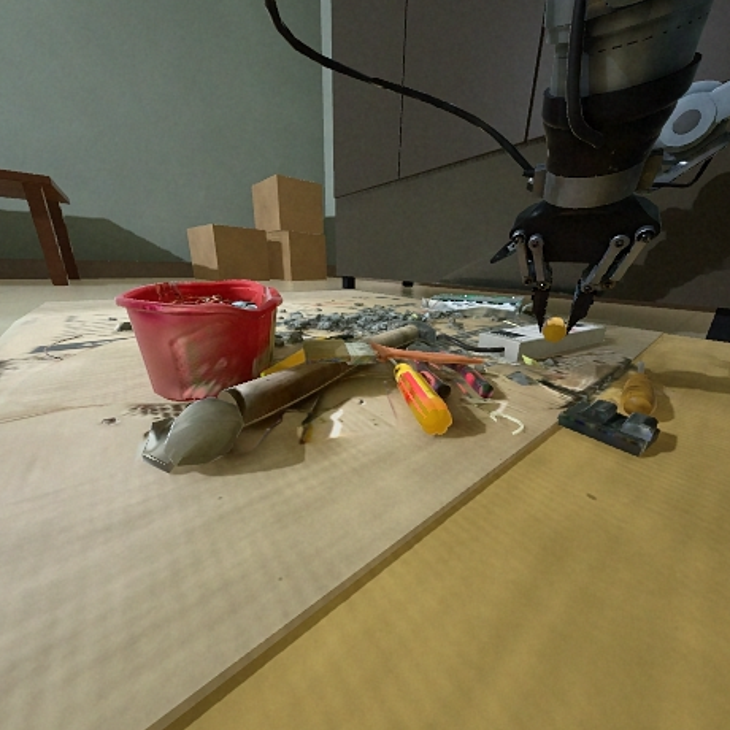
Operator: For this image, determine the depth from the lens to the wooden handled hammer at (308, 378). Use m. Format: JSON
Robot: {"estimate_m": 0.254}
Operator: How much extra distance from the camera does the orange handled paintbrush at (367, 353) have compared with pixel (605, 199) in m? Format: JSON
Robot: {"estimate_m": 0.103}
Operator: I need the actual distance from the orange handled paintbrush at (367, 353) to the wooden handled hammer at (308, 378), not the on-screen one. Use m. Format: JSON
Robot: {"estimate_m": 0.062}
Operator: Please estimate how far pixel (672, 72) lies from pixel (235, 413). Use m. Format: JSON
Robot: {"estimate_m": 0.290}
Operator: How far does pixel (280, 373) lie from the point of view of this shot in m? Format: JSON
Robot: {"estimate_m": 0.241}
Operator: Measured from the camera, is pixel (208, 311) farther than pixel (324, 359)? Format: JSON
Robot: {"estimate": false}
